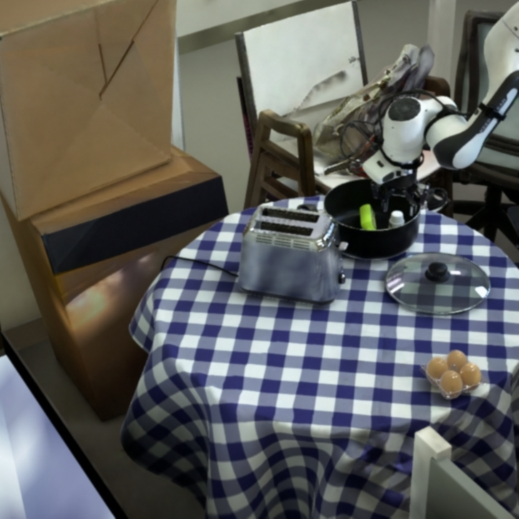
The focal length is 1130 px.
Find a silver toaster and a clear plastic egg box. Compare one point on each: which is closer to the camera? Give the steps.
Silver toaster: pixel (288, 271), depth ≈ 266.3 cm
Clear plastic egg box: pixel (450, 376), depth ≈ 236.3 cm
Compare the depths: 236.3 < 266.3
Closer to the camera: clear plastic egg box
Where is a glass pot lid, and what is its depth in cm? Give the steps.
Position in the image: (421, 277)
Opposite edges: (384, 284), (490, 284)
Size in pixels = 490 − 384 = 106 px
Real size ≈ 24.8 cm
Distance from the camera = focal length × real size / size in pixels = 1130 × 24.8 / 106 = 264.4 cm
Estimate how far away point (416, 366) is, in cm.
249.7
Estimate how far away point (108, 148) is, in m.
3.146
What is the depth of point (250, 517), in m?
2.547
